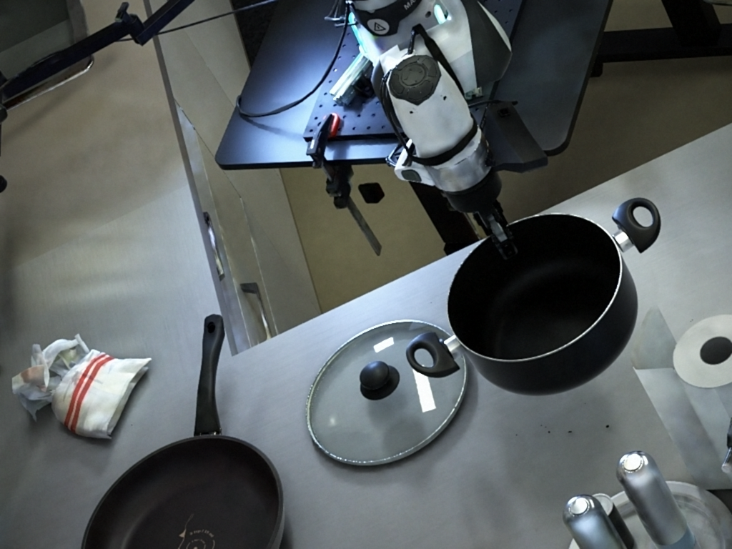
Query: what depth is the white towel @ (75, 389) at
Roughly is fine.
Result: 3.6 m
Query: How far is the black pot @ (547, 348) from the steel mill @ (653, 485)? Roughly is fine.
Result: 0.4 m
Query: What's the depth of the steel mill @ (653, 485) in this frame? Roughly is fine.
Result: 2.8 m
Query: Compute the depth of the black pot @ (547, 348) in camera coordinates. Roughly is fine.
Result: 3.2 m
Query: I wonder if point (630, 341) is further away from the camera than point (670, 126).
Result: nope
Query: Compared with point (655, 346), is point (8, 110) farther from the camera?
Result: yep
